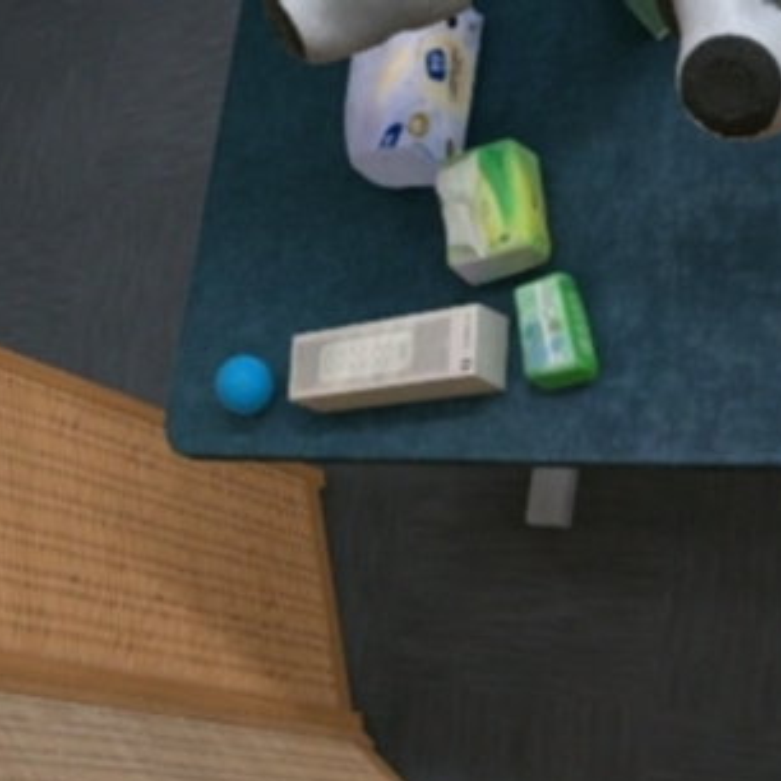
Find the true width of the long grey white box at (442, 343). Answer in cm. Return JSON.
Answer:
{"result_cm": 9}
real length of the small green wipes pack at (550, 302), in cm? Return JSON.
Answer:
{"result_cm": 12}
I'd like to know the width of the yellow green tissue pack at (491, 225). Answer in cm. Return JSON.
Answer:
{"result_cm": 10}
In the real world, how wide is the small green wipes pack at (550, 302), in cm? Return JSON.
Answer:
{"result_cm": 7}
